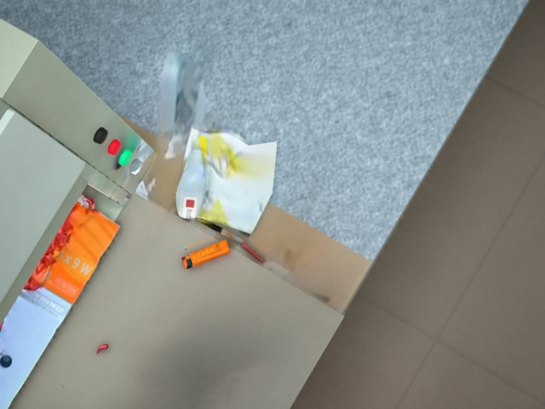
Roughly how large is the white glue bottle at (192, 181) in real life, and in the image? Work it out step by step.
Real span ≈ 12.3 cm
Endpoints: (187, 218), (197, 148)
Span in the image = sqrt((197 - 187)^2 + (218 - 148)^2) = 71 px
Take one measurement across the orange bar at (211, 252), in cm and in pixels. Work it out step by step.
Real span ≈ 8.3 cm
Endpoints: (183, 264), (228, 245)
Span in the image = sqrt((228 - 183)^2 + (264 - 245)^2) = 49 px
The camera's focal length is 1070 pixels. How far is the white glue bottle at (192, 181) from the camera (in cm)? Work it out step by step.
Distance = focal length * real span / span in the image = 1070 * 12.3 / 71 = 185.4 cm
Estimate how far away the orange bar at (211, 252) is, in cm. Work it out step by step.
Distance = focal length * real span / span in the image = 1070 * 8.3 / 49 = 181.2 cm
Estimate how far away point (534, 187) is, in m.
2.483
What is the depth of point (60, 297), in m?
1.844
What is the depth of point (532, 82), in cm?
253.0
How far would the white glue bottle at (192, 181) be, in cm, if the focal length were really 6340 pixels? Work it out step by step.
Distance = focal length * real span / span in the image = 6340 * 12.3 / 71 = 1098.3 cm
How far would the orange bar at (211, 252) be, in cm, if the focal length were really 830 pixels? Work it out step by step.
Distance = focal length * real span / span in the image = 830 * 8.3 / 49 = 140.6 cm
